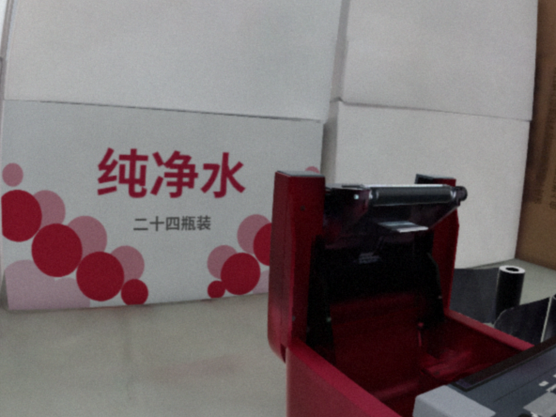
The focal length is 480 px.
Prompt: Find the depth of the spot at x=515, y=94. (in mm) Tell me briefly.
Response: Somewhere near 622 millimetres.

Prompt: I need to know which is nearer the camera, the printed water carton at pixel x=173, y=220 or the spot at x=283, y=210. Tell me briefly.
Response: Should be the spot at x=283, y=210.

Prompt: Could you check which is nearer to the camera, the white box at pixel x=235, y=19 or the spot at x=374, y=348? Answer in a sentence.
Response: The spot at x=374, y=348 is closer to the camera.

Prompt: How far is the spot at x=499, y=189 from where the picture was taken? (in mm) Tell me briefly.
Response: 642 millimetres, roughly.

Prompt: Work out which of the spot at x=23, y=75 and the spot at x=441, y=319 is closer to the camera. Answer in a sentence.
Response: That's the spot at x=441, y=319.

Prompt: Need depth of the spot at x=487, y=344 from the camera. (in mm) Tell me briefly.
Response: 250 millimetres from the camera.

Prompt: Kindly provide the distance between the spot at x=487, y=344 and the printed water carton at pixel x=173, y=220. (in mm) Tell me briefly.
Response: ~315 millimetres

